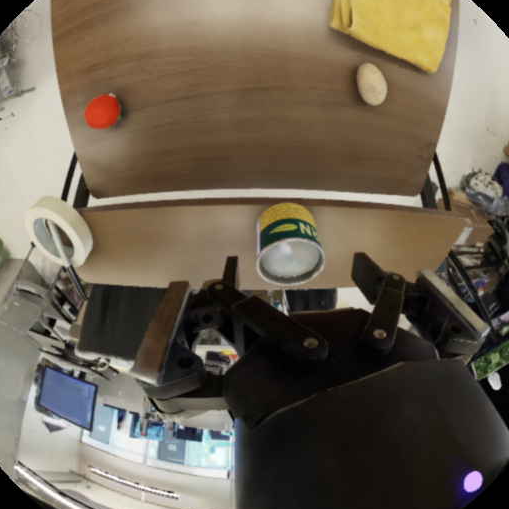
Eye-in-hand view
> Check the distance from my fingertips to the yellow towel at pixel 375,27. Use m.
Distance is 0.306 m.
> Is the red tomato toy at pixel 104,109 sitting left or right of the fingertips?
My answer: left.
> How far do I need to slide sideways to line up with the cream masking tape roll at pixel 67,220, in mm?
Around 254 mm left.
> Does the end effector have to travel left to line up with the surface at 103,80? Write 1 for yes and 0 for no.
1
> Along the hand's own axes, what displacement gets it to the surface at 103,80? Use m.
Go 0.248 m left, 0.215 m up and 0.144 m forward.
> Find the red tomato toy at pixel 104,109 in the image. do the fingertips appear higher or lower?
The fingertips are lower in the image.
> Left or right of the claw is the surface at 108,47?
Left, no doubt.
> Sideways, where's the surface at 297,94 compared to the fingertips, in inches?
1.1 in right, roughly.
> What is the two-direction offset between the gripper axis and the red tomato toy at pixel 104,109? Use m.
Move 0.225 m left and 0.158 m up.
